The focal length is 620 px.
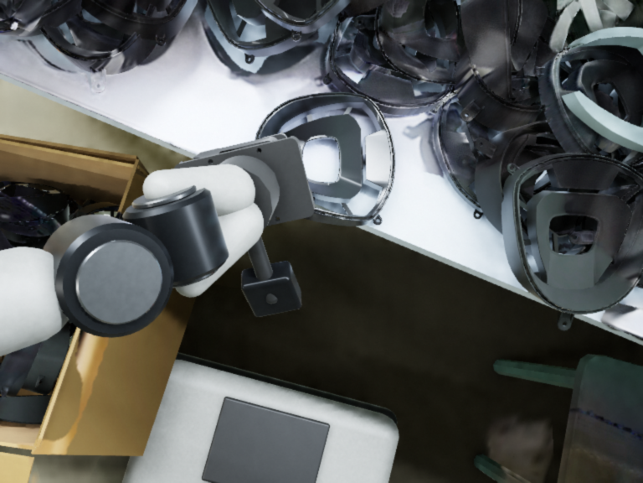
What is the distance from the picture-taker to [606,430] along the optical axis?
0.95m

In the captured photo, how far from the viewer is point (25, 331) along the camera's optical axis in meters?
0.32

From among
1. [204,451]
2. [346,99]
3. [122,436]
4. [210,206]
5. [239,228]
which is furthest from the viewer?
[204,451]

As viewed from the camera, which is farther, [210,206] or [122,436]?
[122,436]

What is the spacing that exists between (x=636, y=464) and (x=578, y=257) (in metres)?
0.54

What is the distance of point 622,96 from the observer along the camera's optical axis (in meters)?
0.62

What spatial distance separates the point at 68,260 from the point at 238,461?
87.6cm

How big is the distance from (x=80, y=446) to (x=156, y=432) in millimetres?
185

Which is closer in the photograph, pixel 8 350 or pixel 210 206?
pixel 8 350

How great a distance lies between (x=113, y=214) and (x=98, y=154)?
0.20 m

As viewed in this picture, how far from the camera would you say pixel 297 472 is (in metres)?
1.12

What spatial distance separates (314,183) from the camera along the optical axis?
0.62 meters

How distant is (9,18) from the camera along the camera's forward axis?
551mm

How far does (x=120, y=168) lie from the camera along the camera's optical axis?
3.240ft

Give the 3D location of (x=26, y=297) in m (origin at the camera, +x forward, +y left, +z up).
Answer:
(0.317, 0.150, -0.028)

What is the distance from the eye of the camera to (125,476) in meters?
1.12

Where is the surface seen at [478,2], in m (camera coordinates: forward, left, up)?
(0.563, -0.142, 0.216)
